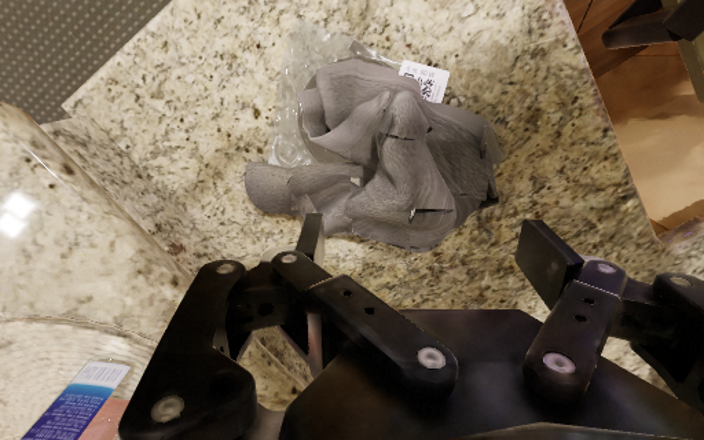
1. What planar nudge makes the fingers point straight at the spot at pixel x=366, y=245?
To center the spot at pixel x=366, y=245 on the tool axis, the gripper moves 2cm left and 15cm down.
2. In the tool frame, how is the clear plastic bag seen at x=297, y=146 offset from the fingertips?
Measured from the fingertips in the gripper's frame, the clear plastic bag seen at x=297, y=146 lies 10cm left, 2cm down and 24cm forward.
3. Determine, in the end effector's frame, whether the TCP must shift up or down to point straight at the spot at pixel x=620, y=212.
To aim directly at the spot at pixel x=620, y=212, the end effector must shift, in its own frame, down.
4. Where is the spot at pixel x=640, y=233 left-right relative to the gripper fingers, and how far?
Measured left/right from the fingertips, the spot at pixel x=640, y=233 sits 32cm right.
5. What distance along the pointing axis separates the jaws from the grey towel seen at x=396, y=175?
The grey towel seen at x=396, y=175 lies ahead of the gripper tips, along the gripper axis, by 15cm.
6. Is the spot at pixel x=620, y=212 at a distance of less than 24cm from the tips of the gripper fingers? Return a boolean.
False
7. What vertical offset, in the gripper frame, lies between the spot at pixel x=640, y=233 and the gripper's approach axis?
Looking through the wrist camera, the vertical separation between the gripper's forward line and the spot at pixel x=640, y=233 is 13cm down.
